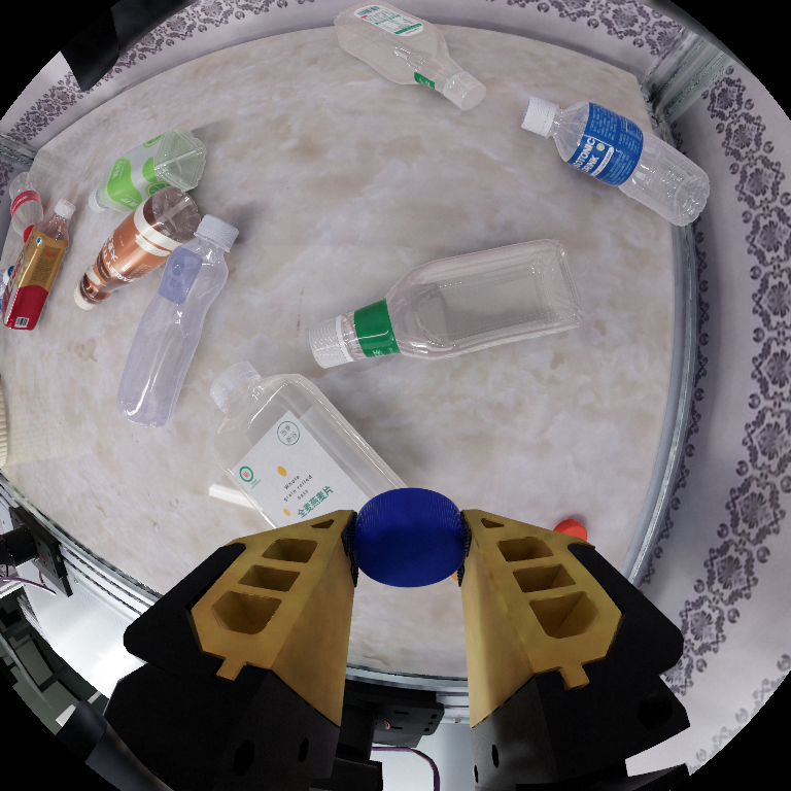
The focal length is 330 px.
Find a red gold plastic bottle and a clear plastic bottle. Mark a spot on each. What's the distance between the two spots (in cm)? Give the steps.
Red gold plastic bottle: pixel (56, 239), depth ≈ 22.6 cm
Clear plastic bottle: pixel (422, 311), depth ≈ 17.5 cm
Difference in the image plane ≈ 47.0 cm
Depth difference = 22.6 − 17.5 = 5.1 cm
Straight-line distance = √(difference in the image plane² + depth difference²) = √(47.0² + 5.1²) = 47.3 cm
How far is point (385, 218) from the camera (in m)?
0.23
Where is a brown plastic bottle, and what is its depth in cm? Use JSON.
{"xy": [134, 248], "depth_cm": 19.0}
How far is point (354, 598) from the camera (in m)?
0.25
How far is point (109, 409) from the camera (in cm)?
26.2
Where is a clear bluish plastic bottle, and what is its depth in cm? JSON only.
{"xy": [150, 366], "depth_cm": 19.8}
